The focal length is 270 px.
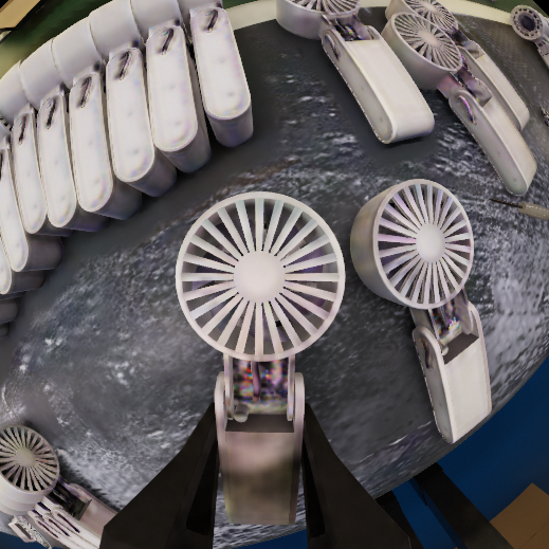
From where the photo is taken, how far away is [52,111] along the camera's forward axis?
0.10m

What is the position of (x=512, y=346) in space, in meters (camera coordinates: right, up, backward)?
(0.198, -0.057, -0.152)

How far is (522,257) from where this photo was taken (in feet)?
0.51

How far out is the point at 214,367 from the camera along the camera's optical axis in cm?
14.8

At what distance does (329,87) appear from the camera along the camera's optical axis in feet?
0.51

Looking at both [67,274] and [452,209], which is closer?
[452,209]

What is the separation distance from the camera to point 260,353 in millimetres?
100

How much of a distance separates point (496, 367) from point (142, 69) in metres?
0.32

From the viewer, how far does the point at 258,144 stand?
152 millimetres

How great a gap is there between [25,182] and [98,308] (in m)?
0.10

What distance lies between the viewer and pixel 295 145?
0.501ft

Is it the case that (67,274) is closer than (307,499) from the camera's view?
No

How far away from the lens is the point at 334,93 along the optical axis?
0.508 feet

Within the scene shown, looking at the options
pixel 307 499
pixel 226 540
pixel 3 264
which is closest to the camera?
pixel 307 499

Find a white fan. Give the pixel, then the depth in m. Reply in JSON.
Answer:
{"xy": [270, 412], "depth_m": 0.112}

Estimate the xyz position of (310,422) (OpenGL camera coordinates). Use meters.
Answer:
(0.014, -0.058, -0.093)

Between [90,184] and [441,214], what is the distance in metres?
0.18

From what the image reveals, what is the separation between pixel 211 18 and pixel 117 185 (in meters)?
0.12
